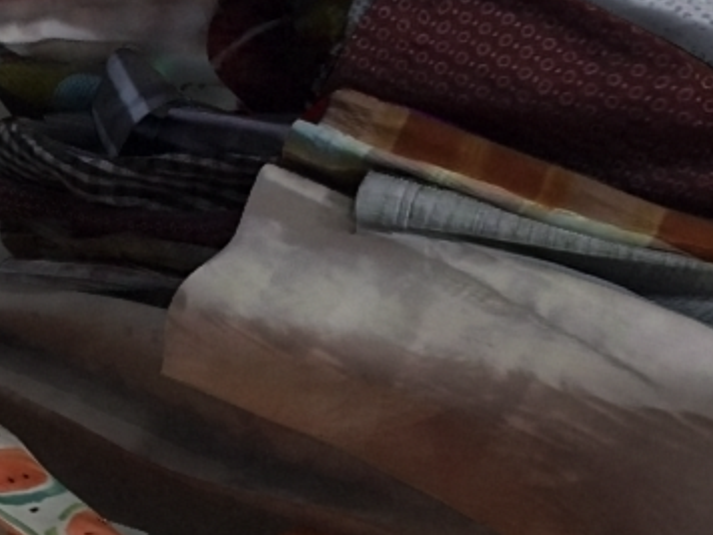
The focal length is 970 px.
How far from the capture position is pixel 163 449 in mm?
665

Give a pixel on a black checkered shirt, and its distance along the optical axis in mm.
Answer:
(5, 149), 709 mm

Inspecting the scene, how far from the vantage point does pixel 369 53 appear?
0.476 m

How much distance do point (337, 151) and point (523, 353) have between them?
0.122m

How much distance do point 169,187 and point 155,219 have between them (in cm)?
2.4

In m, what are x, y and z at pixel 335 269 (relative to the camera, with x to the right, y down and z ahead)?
(-0.010, 0.001, 0.436)

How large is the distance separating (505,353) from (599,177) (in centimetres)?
9.4

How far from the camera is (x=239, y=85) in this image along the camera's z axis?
1.948 feet

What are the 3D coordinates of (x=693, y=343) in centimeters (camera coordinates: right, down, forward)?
(12.8, 3.0, 38.7)

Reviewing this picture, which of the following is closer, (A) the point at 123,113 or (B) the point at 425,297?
(B) the point at 425,297

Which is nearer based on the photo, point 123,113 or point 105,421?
point 123,113

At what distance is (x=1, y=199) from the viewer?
725mm

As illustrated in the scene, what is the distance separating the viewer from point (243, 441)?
25.45 inches

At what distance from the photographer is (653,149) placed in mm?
421

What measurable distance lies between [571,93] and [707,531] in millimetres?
190

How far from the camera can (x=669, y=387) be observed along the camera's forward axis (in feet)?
1.262

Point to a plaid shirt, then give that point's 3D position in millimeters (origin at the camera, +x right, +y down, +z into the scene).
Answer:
(325, 131), at (-15, -61, 444)

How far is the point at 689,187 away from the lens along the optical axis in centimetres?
42.3

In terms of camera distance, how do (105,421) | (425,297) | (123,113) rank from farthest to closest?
(105,421) → (123,113) → (425,297)
